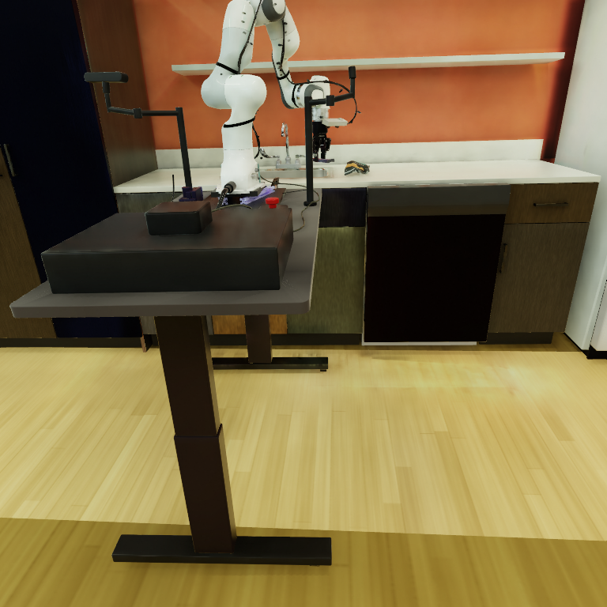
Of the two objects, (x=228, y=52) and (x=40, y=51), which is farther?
(x=40, y=51)

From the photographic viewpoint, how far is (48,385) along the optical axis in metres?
2.163

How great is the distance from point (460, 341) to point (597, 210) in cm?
86.9

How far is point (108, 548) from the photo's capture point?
53.22 inches

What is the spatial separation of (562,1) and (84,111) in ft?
7.547

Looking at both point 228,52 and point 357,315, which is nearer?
point 228,52

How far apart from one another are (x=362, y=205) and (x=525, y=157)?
1.123 meters

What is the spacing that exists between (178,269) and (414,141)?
78.49 inches

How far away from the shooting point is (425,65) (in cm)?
229.1

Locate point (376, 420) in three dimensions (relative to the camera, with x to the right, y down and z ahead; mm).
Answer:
(299, 479, 1851)

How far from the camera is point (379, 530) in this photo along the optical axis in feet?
4.529

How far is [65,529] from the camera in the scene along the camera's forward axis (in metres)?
1.420

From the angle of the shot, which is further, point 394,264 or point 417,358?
point 417,358

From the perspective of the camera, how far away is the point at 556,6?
2219 millimetres

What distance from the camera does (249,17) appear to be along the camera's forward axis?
61.50 inches

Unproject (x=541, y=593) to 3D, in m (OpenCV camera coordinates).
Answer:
(0.626, 0.763, 1.191)

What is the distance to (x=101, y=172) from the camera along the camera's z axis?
6.627 feet
